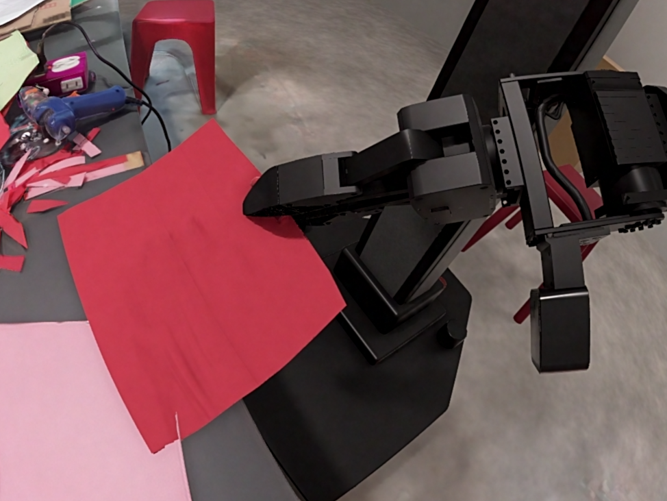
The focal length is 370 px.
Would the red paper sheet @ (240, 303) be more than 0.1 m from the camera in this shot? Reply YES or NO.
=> YES
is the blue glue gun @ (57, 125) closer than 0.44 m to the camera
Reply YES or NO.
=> YES
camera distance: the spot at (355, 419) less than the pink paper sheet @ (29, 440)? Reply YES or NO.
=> NO
